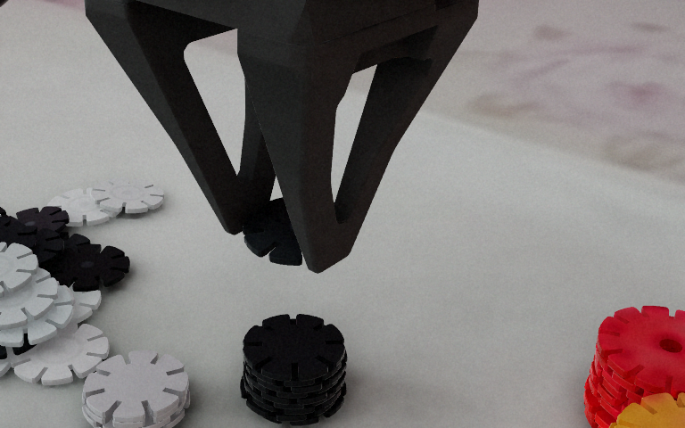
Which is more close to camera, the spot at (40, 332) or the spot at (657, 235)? spot at (40, 332)
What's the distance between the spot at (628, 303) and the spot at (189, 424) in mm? 171
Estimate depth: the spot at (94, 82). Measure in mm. 528
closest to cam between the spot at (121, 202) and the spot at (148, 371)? spot at (148, 371)
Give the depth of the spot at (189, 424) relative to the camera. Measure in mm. 276
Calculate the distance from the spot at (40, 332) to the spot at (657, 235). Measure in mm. 254
